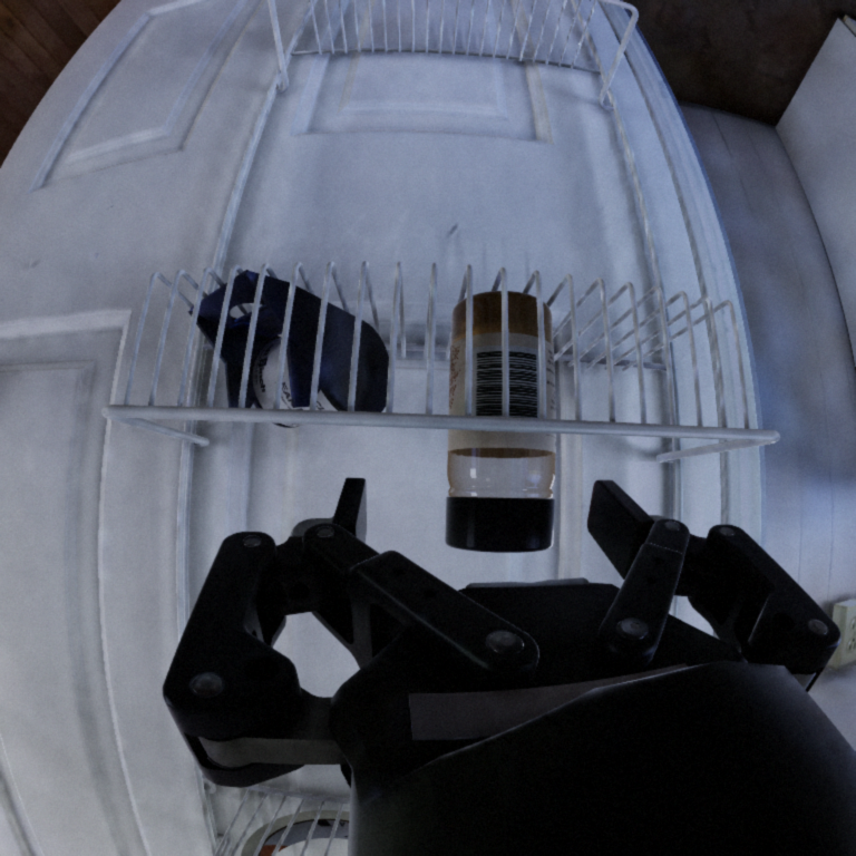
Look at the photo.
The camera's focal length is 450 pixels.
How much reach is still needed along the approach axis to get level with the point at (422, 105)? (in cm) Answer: 23.2
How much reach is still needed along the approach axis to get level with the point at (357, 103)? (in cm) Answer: 23.4
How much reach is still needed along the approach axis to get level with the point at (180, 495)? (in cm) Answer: 5.7
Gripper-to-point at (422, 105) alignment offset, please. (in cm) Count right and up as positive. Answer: -1.1, +24.7
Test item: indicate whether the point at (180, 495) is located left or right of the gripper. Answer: left
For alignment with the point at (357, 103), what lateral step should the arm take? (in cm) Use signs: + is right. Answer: -6.9
